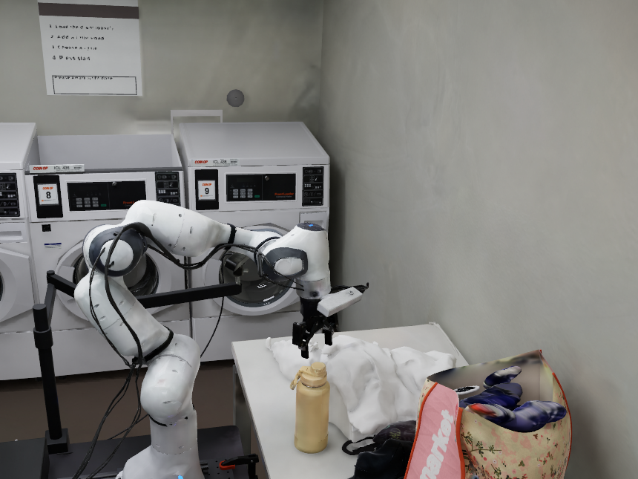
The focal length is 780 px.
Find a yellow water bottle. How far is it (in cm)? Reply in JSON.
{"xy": [305, 419], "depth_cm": 208.7}
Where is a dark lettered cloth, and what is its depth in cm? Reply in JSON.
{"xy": [406, 434], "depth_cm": 204.8}
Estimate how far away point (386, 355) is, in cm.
224.8
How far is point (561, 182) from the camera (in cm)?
200.3
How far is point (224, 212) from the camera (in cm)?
375.7
